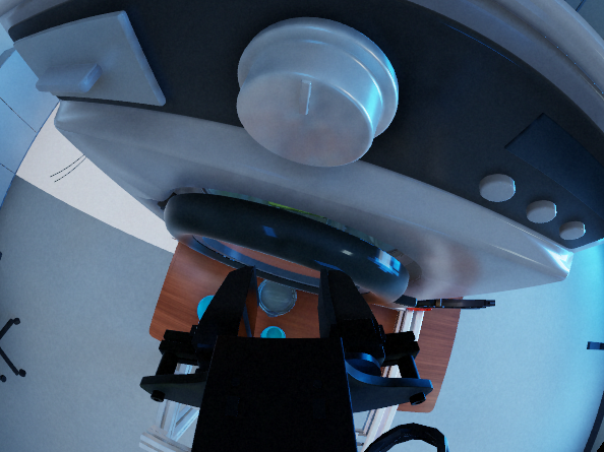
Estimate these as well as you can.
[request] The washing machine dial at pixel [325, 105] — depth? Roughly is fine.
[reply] Close to 2 in.
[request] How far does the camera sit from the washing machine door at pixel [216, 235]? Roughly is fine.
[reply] Its depth is about 6 in.
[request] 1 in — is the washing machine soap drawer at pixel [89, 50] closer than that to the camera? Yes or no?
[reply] No
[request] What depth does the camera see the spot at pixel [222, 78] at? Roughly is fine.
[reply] About 3 in.
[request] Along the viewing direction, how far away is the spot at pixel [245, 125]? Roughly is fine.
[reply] It's roughly 3 in from the lens.
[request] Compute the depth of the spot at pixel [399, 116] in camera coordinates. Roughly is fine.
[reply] Somewhere near 3 in.
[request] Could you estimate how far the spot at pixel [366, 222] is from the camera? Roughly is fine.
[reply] About 5 in.
